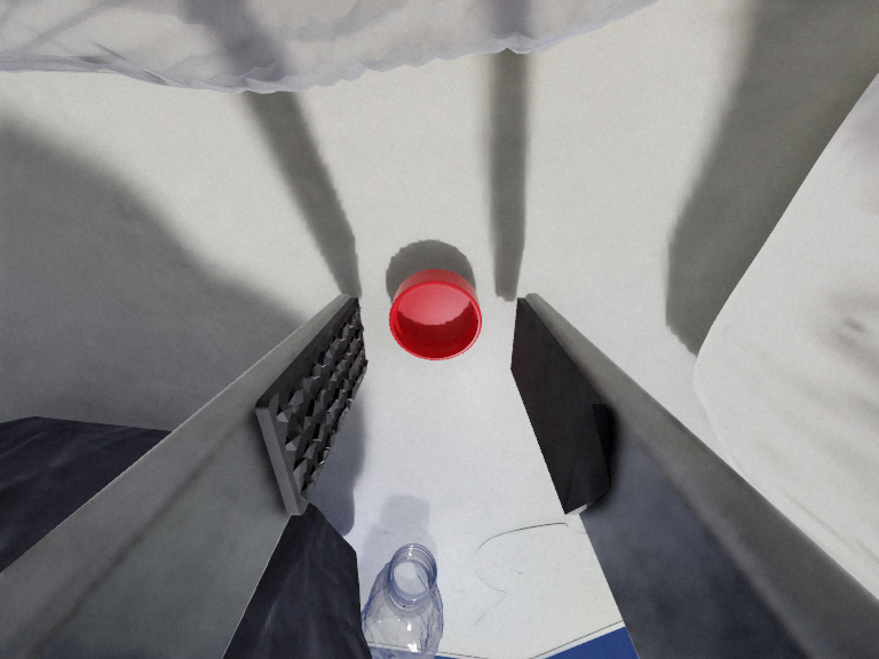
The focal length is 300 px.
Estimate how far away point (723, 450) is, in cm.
8.7
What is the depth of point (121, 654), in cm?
2.5
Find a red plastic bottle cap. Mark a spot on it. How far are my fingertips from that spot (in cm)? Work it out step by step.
Where the fingertips would meet: pixel (438, 334), depth: about 9.3 cm
Red plastic bottle cap: pixel (433, 330), depth: about 11.1 cm
Ahead = object depth - fingertip depth = 11.1 - 9.3 = 1.8 cm
Right of the fingertips: about -0.2 cm
Down from the fingertips: about -0.1 cm
Straight-line distance = sqrt(ahead^2 + right^2 + down^2) = sqrt(1.8^2 + (-0.2)^2 + (-0.1)^2) = 1.8 cm
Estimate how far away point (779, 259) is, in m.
0.074
